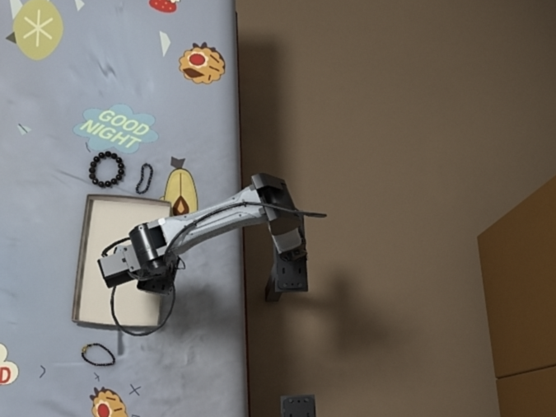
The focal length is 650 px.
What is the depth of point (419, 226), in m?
2.265
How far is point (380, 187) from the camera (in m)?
2.282
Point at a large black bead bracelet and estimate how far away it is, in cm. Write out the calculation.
Location: (92, 171)
Edge pixels: (106, 150), (106, 186)
Size in pixels = 186 − 150 = 36 px
True size ≈ 9.1 cm
Distance = focal length × true size ÷ size in pixels = 650 × 9.1 ÷ 36 = 164.3 cm
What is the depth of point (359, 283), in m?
2.176
